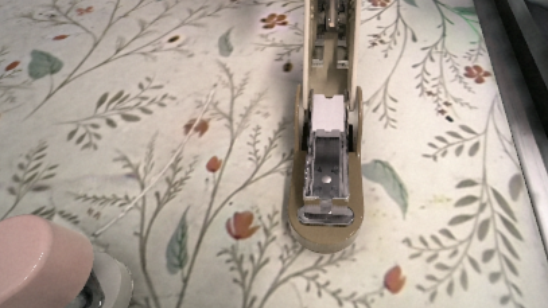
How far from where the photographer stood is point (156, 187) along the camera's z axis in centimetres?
13.8

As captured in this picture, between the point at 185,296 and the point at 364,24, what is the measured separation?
0.179 meters

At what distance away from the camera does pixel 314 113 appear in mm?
123

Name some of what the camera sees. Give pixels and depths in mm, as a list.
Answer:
- beige small stapler (327, 141): 122 mm

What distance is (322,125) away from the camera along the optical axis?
0.389 feet

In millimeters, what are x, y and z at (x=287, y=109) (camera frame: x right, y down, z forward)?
(8, -23, 156)

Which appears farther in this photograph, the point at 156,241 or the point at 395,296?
the point at 156,241

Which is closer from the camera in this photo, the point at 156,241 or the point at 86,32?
the point at 156,241

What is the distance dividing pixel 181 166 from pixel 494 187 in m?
0.132

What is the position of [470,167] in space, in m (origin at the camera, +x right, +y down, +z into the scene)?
(0.085, 0.006, 0.123)

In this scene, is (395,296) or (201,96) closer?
(395,296)

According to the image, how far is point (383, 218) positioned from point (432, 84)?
86 millimetres

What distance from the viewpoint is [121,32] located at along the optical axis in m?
0.215

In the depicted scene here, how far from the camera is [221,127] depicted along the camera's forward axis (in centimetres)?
15.4

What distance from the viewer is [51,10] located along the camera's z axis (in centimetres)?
24.1

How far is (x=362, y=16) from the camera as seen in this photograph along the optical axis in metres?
0.201

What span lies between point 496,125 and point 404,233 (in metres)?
0.075

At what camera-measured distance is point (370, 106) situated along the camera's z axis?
5.95 inches
